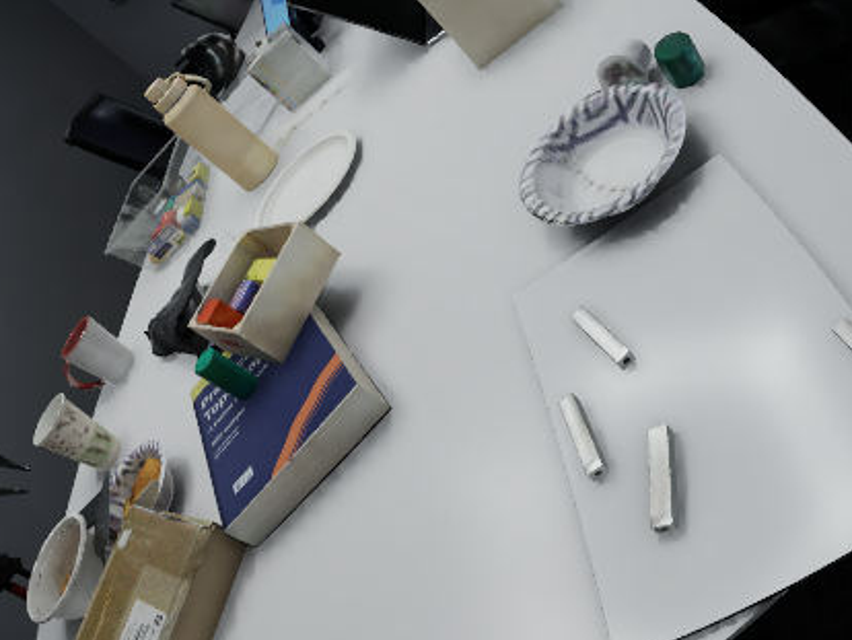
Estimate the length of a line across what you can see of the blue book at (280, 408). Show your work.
True span ≈ 18.6 cm
Opposite edges: (211, 479), (345, 344)
Span in the image = sqrt((345 - 211)^2 + (479 - 344)^2) = 190 px
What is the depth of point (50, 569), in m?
0.743
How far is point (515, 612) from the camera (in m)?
0.345
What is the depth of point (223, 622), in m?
0.520
